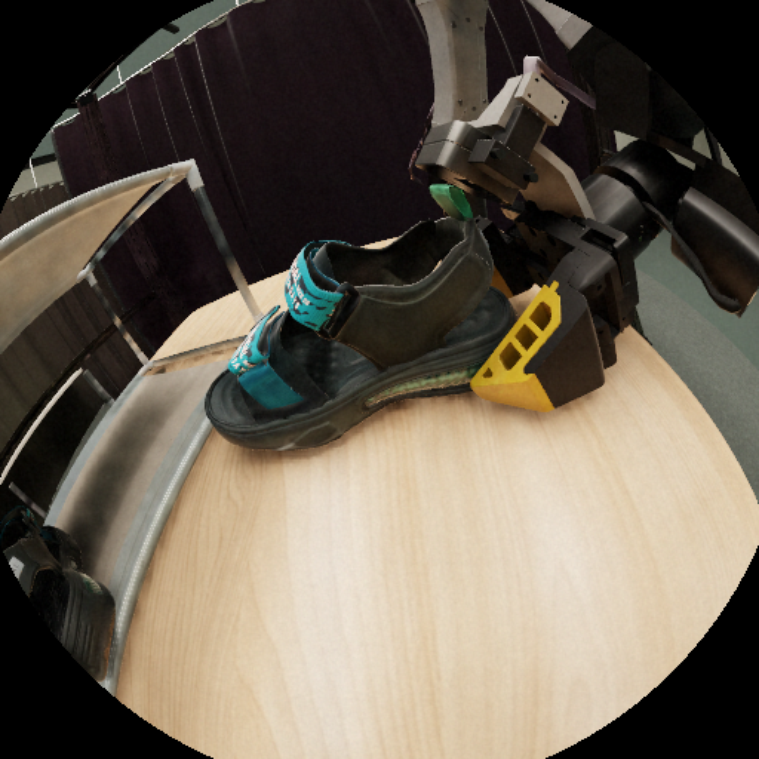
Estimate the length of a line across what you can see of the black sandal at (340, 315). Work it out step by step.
Real size ≈ 9.1 cm
Opposite edges: (307, 244), (384, 407)
Size in the image = √((384 - 307)² + (407 - 244)²) = 180 px
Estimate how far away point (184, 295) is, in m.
1.36
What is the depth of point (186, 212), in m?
1.11
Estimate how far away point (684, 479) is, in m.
0.07
